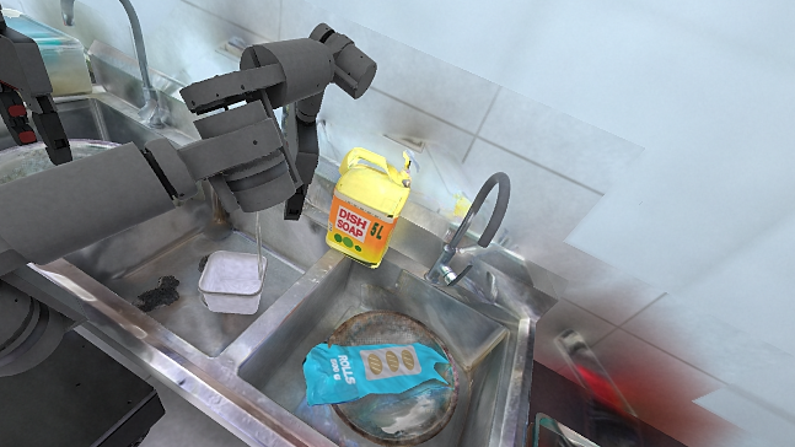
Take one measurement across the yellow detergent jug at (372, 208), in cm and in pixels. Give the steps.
Actual size ≈ 18.3 cm
Edge pixels: (333, 198), (399, 216)
Size in pixels = √((399 − 333)² + (216 − 198)²) = 68 px
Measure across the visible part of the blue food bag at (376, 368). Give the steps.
Actual size ≈ 41.7 cm
Edge pixels: (304, 375), (449, 363)
Size in pixels = √((449 − 304)² + (375 − 363)²) = 145 px
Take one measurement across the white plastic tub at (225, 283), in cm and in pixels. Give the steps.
Actual size ≈ 17.9 cm
Edge pixels: (199, 279), (264, 285)
Size in pixels = √((264 − 199)² + (285 − 279)²) = 65 px
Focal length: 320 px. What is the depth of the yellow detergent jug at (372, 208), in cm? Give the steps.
Distance = focal length × actual size ÷ size in pixels = 320 × 18.3 ÷ 68 = 86.1 cm
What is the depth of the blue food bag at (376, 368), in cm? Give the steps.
Distance = focal length × actual size ÷ size in pixels = 320 × 41.7 ÷ 145 = 92.0 cm
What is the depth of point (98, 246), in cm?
86.5
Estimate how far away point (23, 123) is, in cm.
87.5
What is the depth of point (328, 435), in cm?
82.8
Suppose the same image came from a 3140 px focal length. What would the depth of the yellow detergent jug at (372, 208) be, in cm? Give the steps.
Distance = focal length × actual size ÷ size in pixels = 3140 × 18.3 ÷ 68 = 845.0 cm
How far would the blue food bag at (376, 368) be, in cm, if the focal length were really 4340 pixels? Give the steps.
Distance = focal length × actual size ÷ size in pixels = 4340 × 41.7 ÷ 145 = 1248.1 cm
